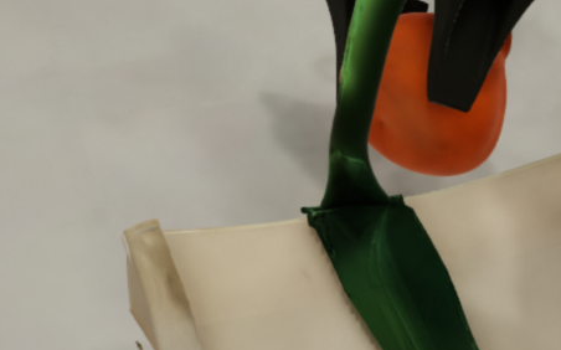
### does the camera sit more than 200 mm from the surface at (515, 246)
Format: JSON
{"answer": true}

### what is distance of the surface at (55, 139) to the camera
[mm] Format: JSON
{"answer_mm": 594}

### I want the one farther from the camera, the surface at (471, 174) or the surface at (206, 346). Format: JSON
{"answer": "surface at (471, 174)"}

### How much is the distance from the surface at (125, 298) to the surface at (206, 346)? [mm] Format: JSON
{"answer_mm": 200}

